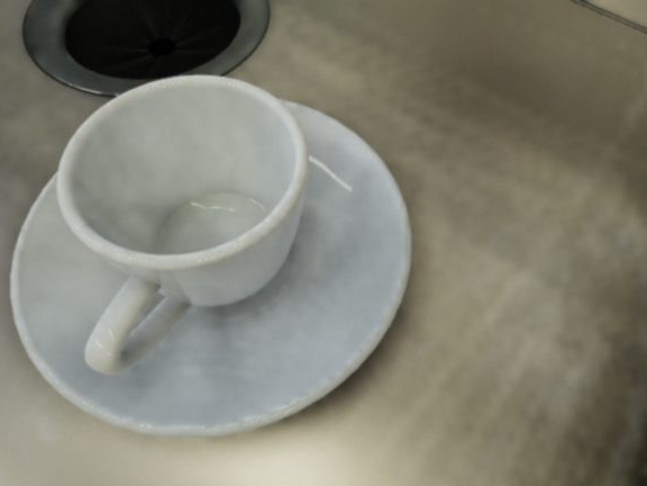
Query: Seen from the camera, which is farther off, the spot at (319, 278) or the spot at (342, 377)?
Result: the spot at (319, 278)
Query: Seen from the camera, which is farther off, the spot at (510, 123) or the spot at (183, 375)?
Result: the spot at (510, 123)
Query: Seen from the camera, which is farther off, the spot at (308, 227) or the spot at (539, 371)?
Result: the spot at (308, 227)
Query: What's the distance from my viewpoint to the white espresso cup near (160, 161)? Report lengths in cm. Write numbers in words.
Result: sixteen centimetres
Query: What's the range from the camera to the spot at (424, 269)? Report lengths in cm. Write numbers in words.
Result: seventeen centimetres
